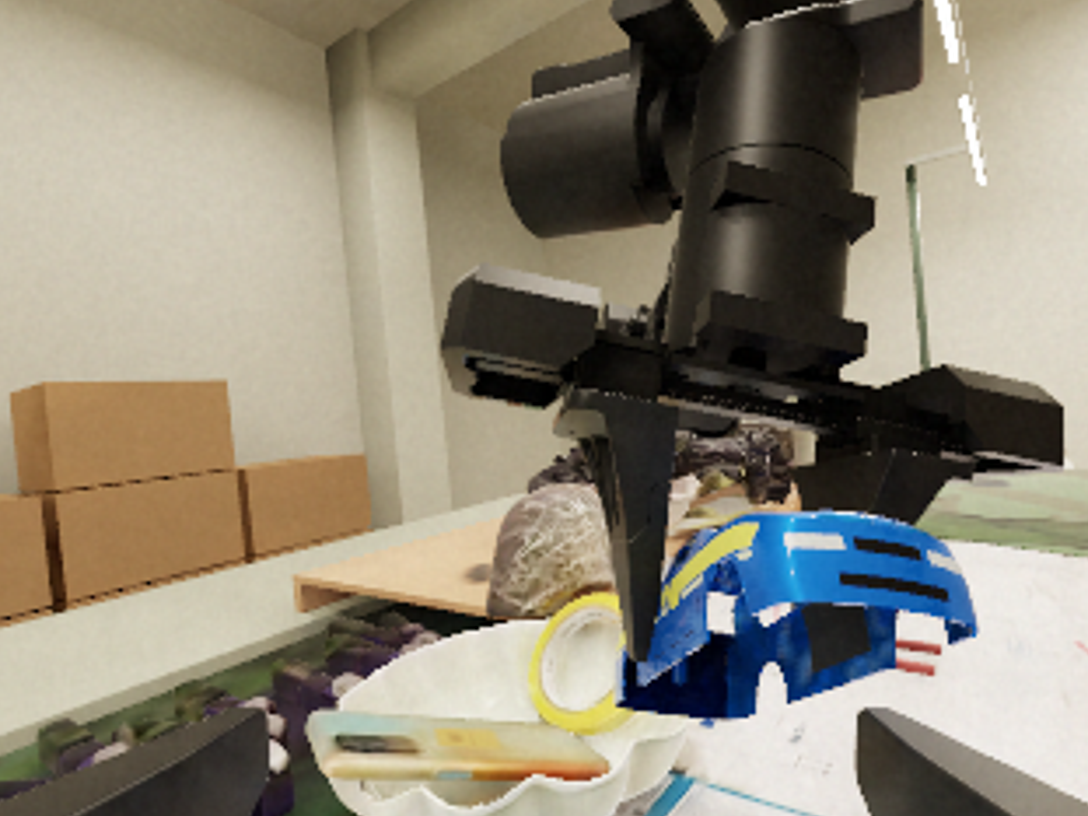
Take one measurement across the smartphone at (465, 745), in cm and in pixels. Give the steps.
Real size: about 16.1 cm
Edges: (312, 745), (591, 745)
Size in pixels = 591 - 312 = 279 px
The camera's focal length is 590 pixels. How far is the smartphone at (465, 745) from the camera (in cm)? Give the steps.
Distance = focal length * real size / size in pixels = 590 * 16.1 / 279 = 34.0 cm
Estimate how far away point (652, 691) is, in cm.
21.0
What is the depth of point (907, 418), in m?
0.195
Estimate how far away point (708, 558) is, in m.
0.136
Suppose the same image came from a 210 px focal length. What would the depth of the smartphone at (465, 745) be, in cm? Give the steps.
Distance = focal length * real size / size in pixels = 210 * 16.1 / 279 = 12.1 cm
